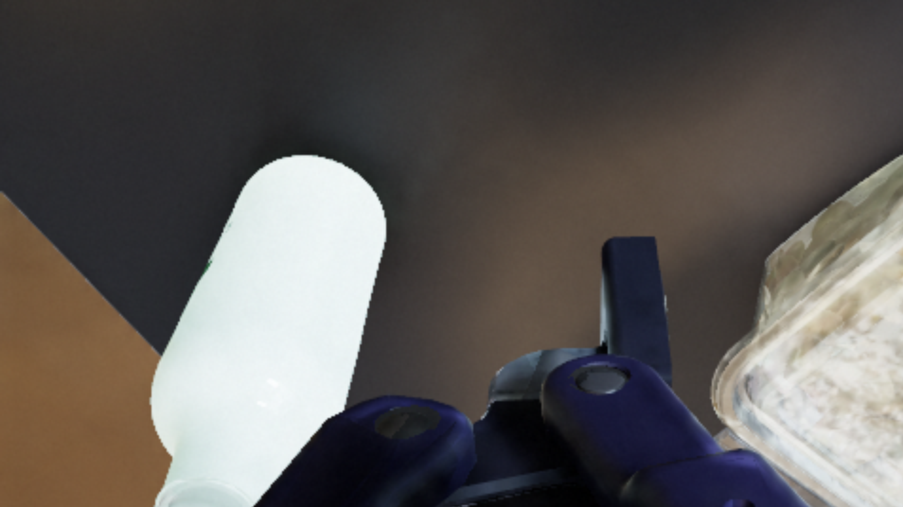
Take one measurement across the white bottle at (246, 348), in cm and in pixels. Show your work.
Physical size ≈ 4.6 cm
Endpoints: (175, 331), (351, 375)
Size in pixels = √((351 − 175)² + (375 − 331)²) = 181 px
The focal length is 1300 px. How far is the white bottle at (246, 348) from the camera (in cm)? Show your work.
Depth = focal length × physical size / size in pixels = 1300 × 4.6 / 181 = 33.0 cm
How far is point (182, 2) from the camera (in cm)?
37.5
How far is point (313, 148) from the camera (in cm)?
40.2
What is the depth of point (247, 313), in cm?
33.1
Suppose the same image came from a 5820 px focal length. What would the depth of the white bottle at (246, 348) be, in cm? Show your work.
Depth = focal length × physical size / size in pixels = 5820 × 4.6 / 181 = 147.9 cm
